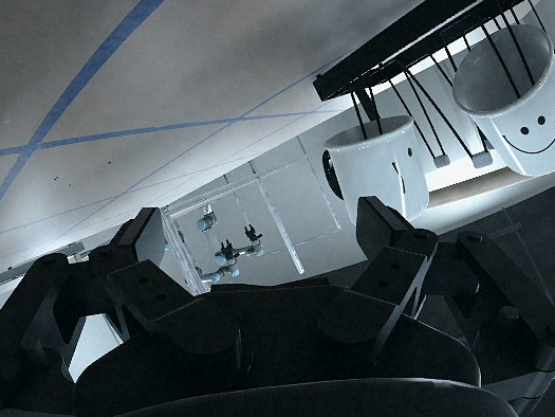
Prompt: Is the black metal cup rack at (382, 46) or point (84, 79) nearer my end effector? Answer in JSON.
Response: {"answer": "point (84, 79)"}

Prompt: Which direction and how far sideways to align the fingertips with point (295, 54), in inches? Answer in JSON. Positive means right.
Response: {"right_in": 1.3}

Prompt: Could you estimate how far point (552, 129) is from the fingertips of the gripper, in inches? Answer in JSON.
Response: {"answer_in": 8.6}

Prompt: How far forward must the end effector still travel before its fingertips draw level with point (295, 54), in inches? Answer in JSON.
Response: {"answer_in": 4.9}

Prompt: In the wrist camera image, does the gripper need to move up or down to point straight at point (295, 54)? Answer in JSON.
Response: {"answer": "up"}

